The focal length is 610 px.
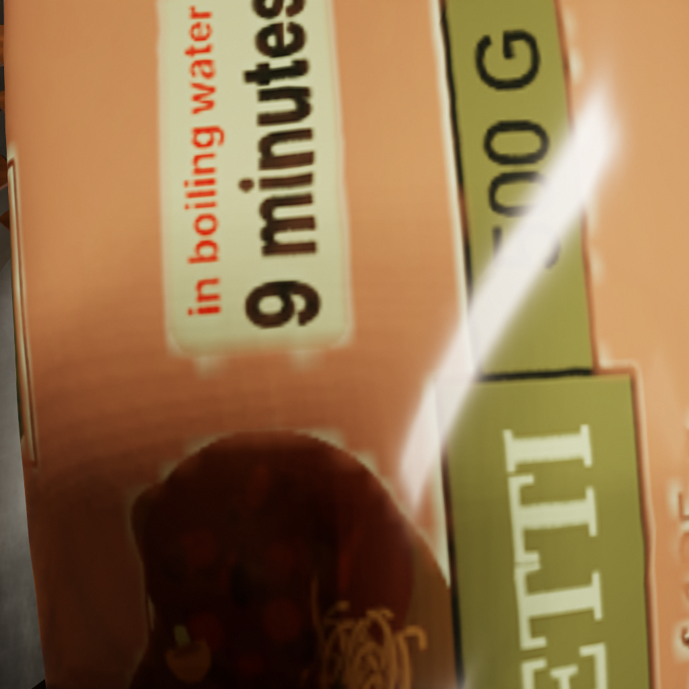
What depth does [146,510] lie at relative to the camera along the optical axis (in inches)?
2.46

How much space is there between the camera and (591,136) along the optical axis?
0.064 metres

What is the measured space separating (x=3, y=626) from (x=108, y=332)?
0.206m

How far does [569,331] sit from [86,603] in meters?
0.059

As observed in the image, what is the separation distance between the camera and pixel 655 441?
6.2 cm

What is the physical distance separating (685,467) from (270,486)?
0.043 meters

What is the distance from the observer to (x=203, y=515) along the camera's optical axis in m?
0.061

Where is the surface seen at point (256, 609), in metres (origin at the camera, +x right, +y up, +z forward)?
(-0.008, -0.026, 0.058)

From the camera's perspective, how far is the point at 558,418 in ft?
0.198

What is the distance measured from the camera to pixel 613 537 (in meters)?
0.060

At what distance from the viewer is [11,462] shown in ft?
0.772

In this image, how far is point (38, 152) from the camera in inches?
2.62

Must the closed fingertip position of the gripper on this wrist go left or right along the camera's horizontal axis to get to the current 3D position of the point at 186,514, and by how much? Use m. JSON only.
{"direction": "left", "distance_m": 0.021}

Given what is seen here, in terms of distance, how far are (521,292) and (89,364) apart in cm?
4.6

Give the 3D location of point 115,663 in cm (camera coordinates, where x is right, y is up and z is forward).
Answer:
(-2.4, -3.4, 6.4)

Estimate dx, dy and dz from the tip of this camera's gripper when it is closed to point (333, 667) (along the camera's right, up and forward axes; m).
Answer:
(-0.006, 0.018, -0.034)

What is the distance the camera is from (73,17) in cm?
6.8

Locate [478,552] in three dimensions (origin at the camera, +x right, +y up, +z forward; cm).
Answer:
(1.3, -2.0, 5.8)

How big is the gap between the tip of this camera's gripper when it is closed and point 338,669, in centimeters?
3.8
